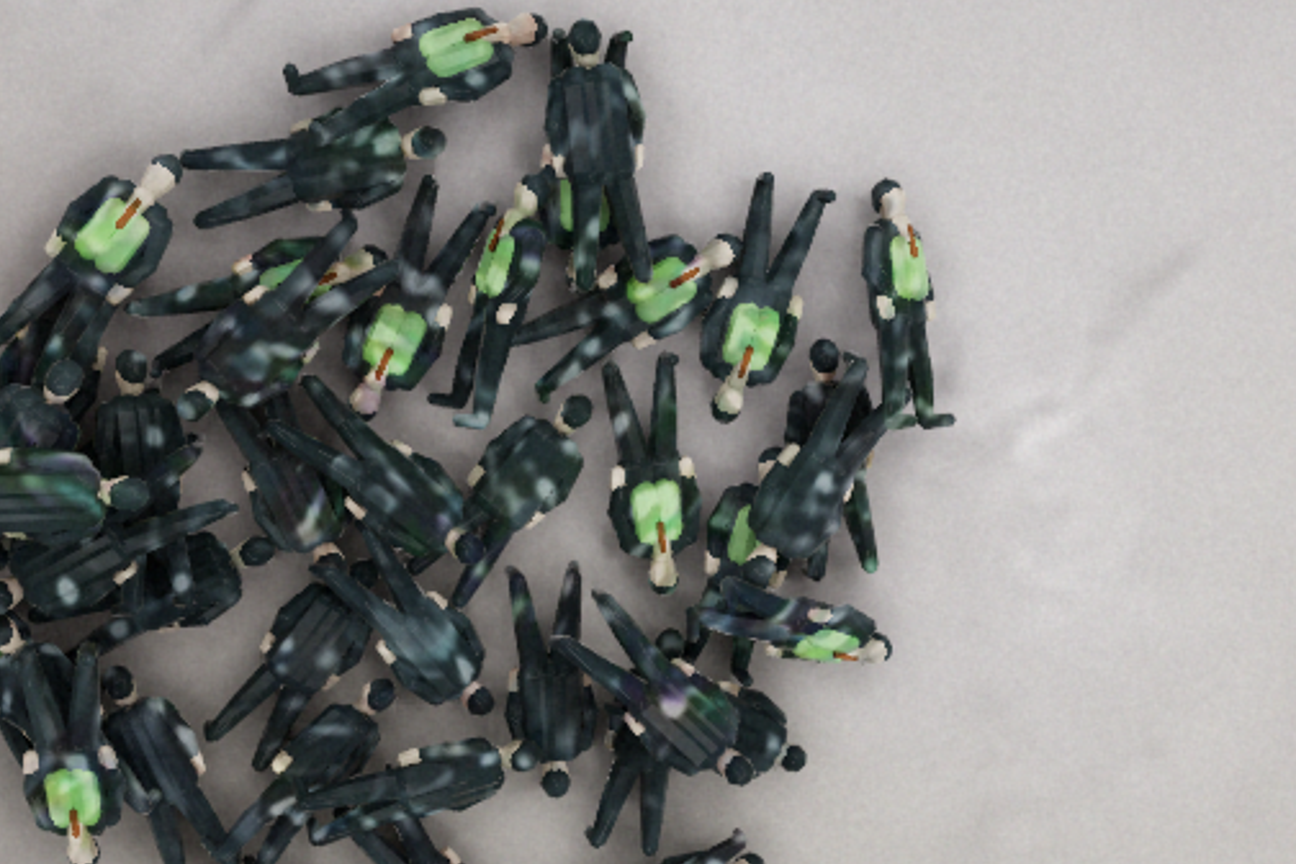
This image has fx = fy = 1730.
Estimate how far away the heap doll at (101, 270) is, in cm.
21.4
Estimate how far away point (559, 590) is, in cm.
24.9
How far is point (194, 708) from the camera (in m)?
0.248
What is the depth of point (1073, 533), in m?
0.256
